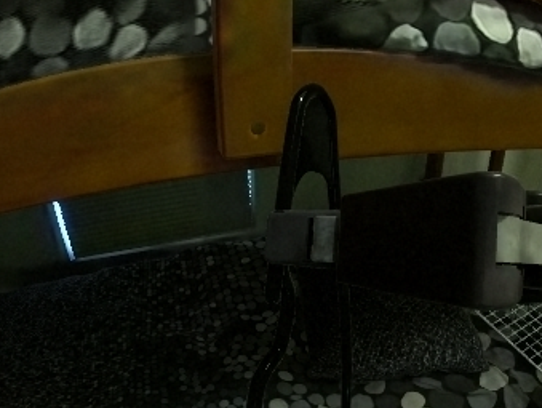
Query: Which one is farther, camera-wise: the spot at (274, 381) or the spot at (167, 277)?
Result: spot at (167, 277)
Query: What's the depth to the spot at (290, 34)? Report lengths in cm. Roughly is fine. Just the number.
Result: 23
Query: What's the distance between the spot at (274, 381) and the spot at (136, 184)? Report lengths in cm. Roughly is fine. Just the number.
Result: 69
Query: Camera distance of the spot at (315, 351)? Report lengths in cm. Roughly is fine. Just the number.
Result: 83
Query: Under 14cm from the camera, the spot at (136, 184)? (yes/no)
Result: No.
